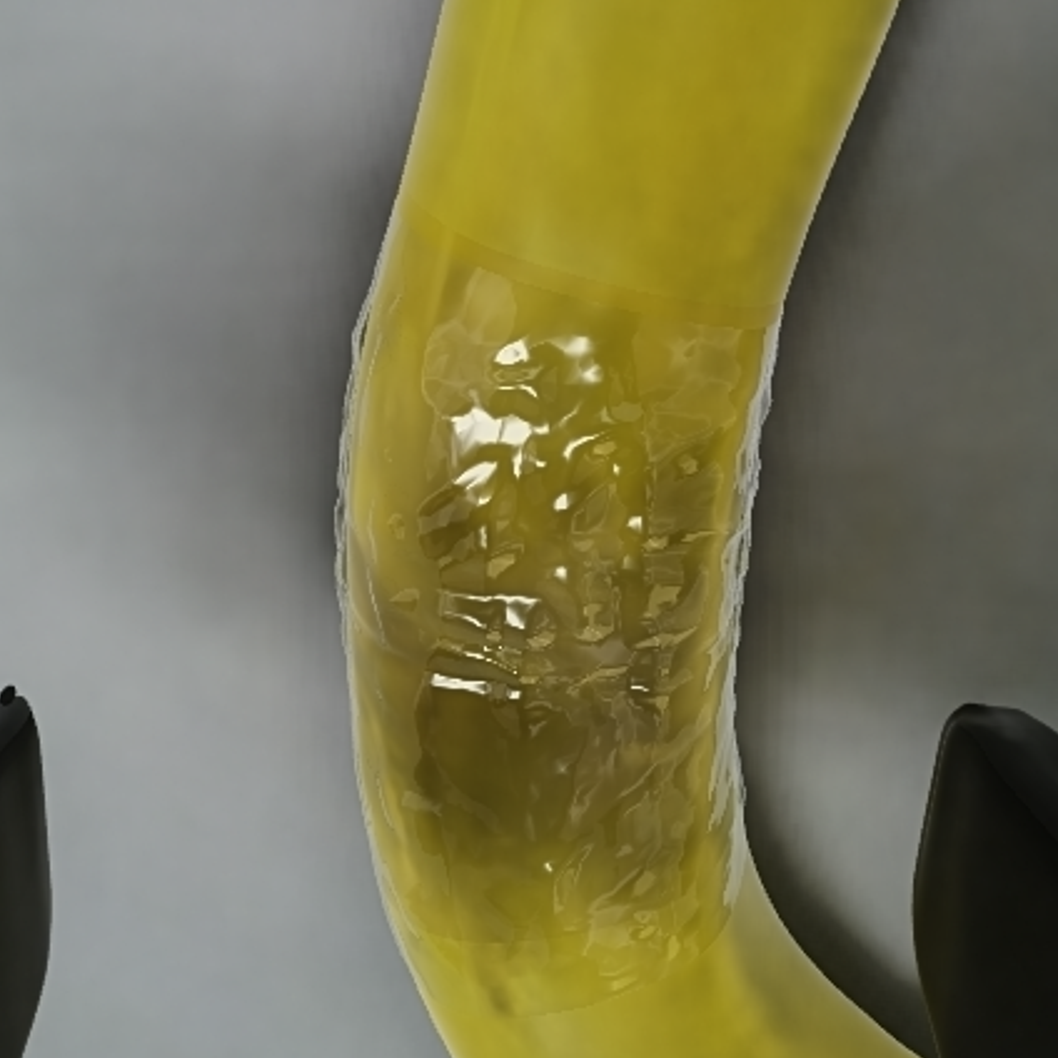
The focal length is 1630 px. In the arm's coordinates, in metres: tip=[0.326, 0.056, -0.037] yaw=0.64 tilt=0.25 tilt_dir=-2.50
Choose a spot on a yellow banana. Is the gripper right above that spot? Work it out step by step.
Yellow banana: pixel (729, 48)
Where the gripper would land: (507, 722)
Offset right in the picture ~ 0.014 m
Offset up in the picture ~ 0.054 m
Picture right, in the arm's axes = (cos(yaw), sin(yaw)) = (cos(0.64), sin(0.64)) = (0.802, 0.597)
Picture up, in the arm's axes = (-sin(yaw), cos(yaw)) = (-0.597, 0.802)
Move = offset right * picture right + offset up * picture up = 0.014 * (0.802, 0.597) + 0.054 * (-0.597, 0.802) = (-0.021, 0.052) m
Target = tip + move = (0.326, 0.056) + (-0.021, 0.052) = (0.305, 0.108) m
Distance to move = sqrt((-0.021)**2 + 0.052**2) = 0.056 m
Lined up (within 0.02 m)? 0.056 >= 0.02, so no
